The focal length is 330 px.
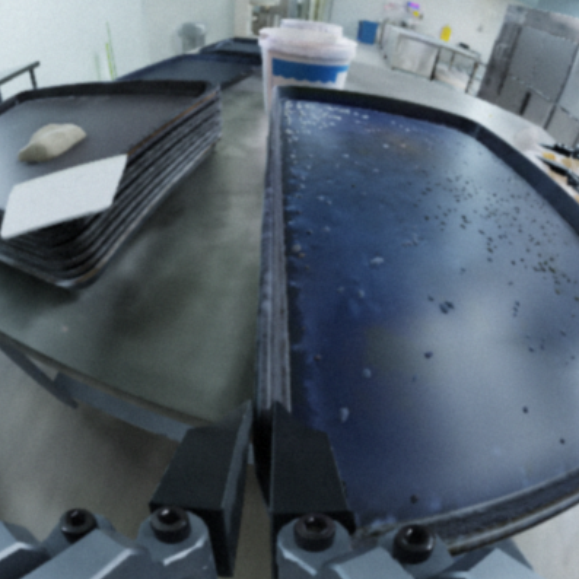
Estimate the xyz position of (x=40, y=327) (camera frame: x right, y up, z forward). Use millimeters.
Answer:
(-270, -42, 279)

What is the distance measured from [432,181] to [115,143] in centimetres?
38.8

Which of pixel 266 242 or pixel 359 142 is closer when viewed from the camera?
pixel 266 242

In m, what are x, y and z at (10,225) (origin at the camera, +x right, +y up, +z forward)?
(-0.240, 0.055, 0.204)

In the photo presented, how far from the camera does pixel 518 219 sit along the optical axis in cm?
27.8

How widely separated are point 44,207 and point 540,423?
38.3cm

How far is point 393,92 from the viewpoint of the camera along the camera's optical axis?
0.931 m

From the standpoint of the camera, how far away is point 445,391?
0.135 metres

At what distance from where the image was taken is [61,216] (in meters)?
0.215

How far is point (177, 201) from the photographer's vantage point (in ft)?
1.398

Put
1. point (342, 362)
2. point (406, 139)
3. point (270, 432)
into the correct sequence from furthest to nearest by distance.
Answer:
1. point (406, 139)
2. point (342, 362)
3. point (270, 432)

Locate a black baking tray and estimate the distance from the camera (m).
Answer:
(164, 101), 0.461 m

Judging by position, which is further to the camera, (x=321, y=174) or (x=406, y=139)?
(x=406, y=139)

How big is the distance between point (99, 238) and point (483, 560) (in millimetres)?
359

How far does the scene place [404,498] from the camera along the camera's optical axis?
0.330 feet

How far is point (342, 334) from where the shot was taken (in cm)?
15.4

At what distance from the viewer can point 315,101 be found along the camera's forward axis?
1.612ft

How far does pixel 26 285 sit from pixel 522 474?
484 mm

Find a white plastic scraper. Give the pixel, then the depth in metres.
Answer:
(38, 201), 0.226 metres
